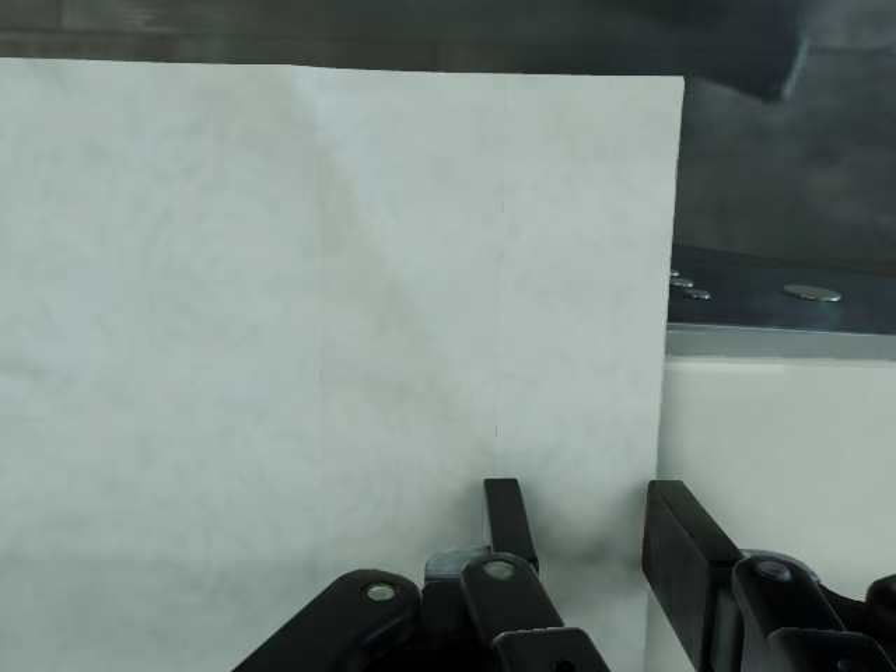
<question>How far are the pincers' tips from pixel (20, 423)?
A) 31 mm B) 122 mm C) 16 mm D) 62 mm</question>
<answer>B</answer>
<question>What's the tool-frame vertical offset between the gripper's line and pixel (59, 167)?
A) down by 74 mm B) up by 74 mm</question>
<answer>B</answer>
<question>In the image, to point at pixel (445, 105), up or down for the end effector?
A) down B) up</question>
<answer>B</answer>
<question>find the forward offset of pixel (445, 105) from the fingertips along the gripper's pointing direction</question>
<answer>7 mm</answer>
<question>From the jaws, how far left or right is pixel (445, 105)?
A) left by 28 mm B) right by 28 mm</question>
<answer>A</answer>
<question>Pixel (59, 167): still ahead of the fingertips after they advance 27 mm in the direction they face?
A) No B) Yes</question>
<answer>A</answer>
